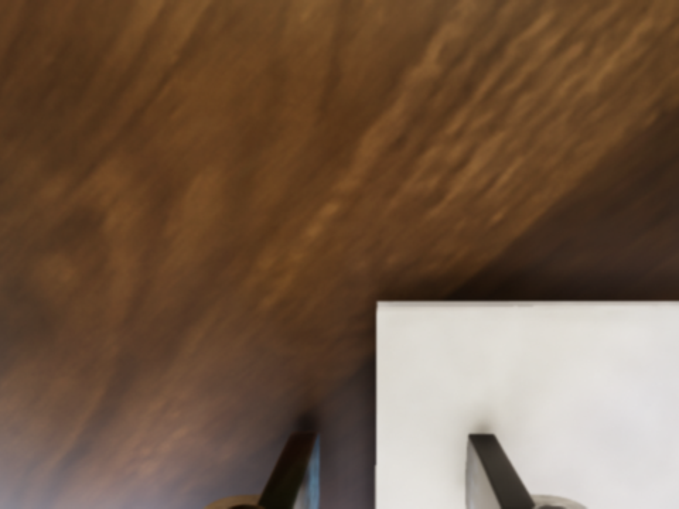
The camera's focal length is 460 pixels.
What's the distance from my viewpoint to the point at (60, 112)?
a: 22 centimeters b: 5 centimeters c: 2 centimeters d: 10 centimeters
d
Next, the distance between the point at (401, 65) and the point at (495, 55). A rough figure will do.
2 centimeters
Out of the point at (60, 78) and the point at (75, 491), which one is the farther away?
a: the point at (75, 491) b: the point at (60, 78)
a
